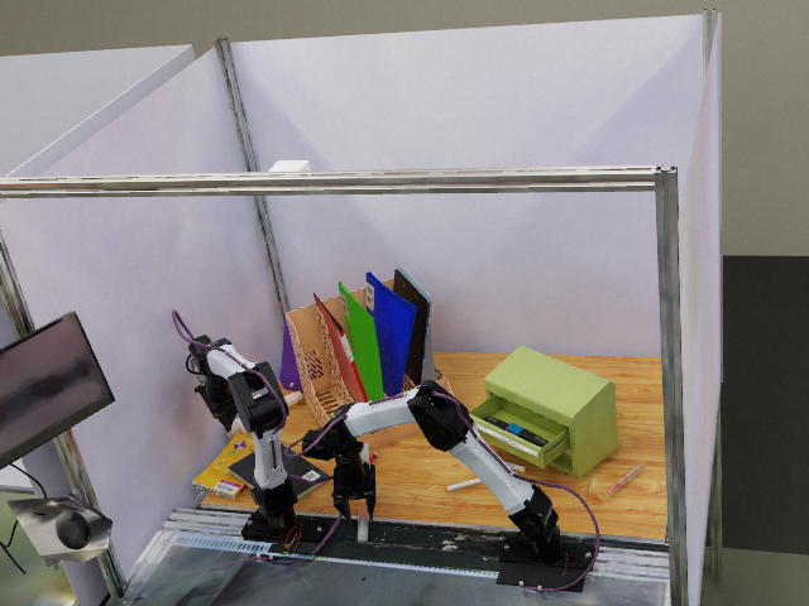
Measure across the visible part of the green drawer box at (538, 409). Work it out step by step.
Actual size ≈ 33.6 cm
Opposite edges: (485, 388), (617, 441)
Size in the image = √((617 − 485)² + (441 − 388)²) = 142 px
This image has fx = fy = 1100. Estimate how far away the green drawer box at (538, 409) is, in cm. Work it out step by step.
Depth = focal length × actual size / size in the image = 1100 × 33.6 / 142 = 260.3 cm
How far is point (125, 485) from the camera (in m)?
2.49
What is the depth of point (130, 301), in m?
2.49
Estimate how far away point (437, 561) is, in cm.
238.4
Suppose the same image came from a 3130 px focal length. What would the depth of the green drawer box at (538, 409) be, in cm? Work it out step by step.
Depth = focal length × actual size / size in the image = 3130 × 33.6 / 142 = 740.6 cm
